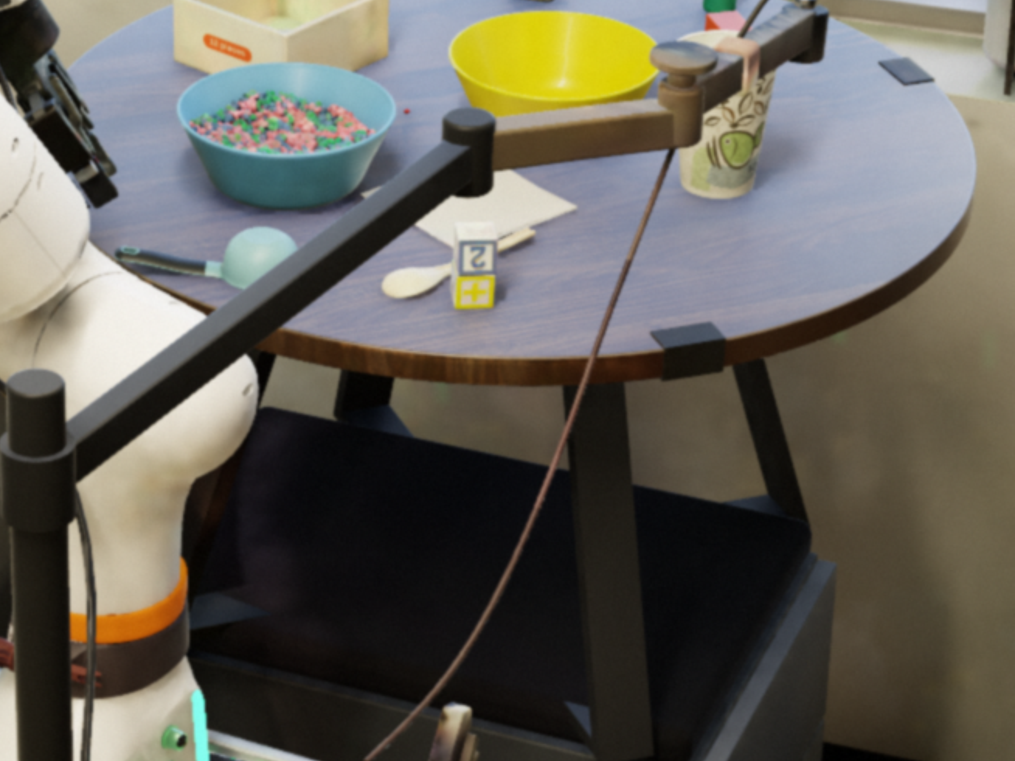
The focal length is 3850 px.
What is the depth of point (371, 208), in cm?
234.6
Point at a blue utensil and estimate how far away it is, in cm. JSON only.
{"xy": [253, 263], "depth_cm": 292.8}
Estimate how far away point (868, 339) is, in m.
3.860
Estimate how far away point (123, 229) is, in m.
3.033
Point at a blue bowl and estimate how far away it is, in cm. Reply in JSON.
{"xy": [289, 174], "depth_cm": 300.8}
